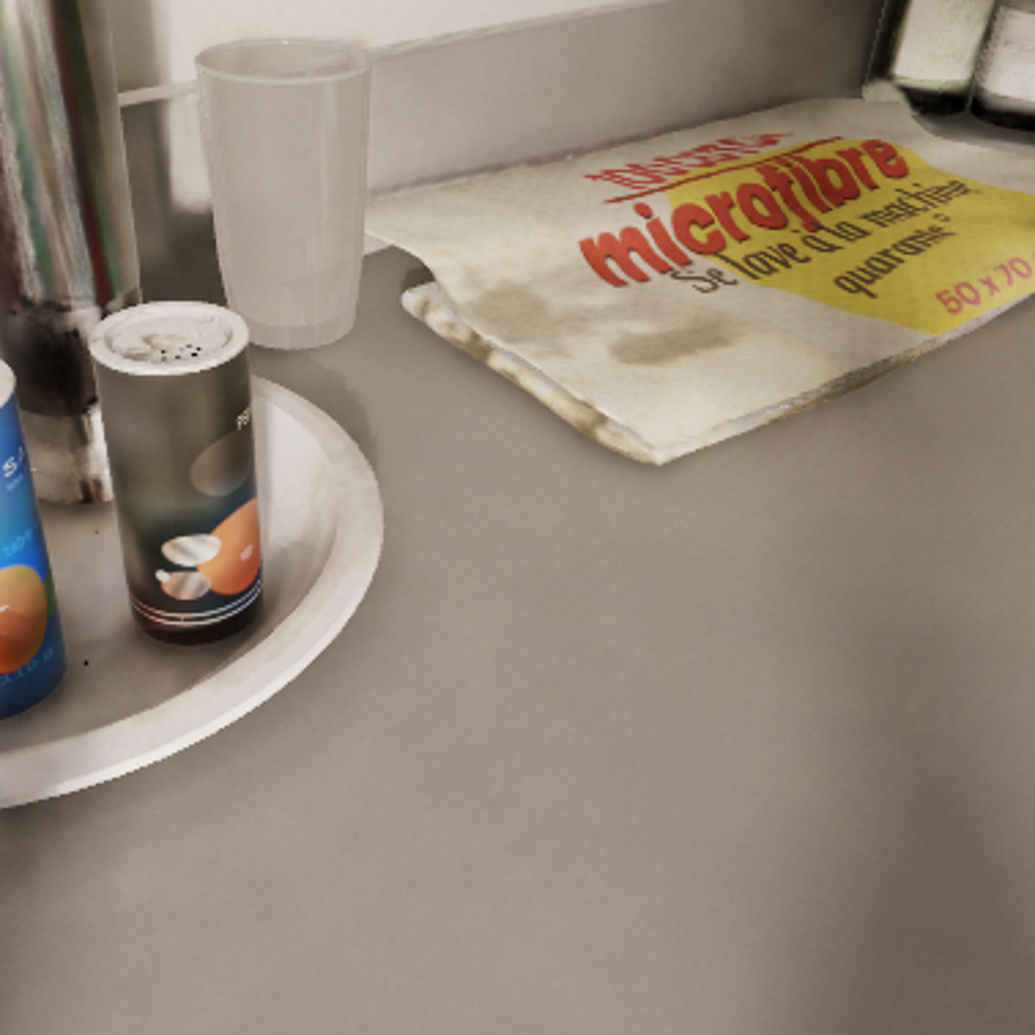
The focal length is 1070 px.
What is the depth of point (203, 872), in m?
0.249
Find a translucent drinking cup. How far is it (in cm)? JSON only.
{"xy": [258, 108], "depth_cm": 41.0}
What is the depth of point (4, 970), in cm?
22.8
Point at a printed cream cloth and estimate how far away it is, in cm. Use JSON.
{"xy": [622, 261], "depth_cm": 52.7}
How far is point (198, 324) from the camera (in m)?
0.285
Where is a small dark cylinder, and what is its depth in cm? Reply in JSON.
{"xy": [198, 423], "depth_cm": 27.0}
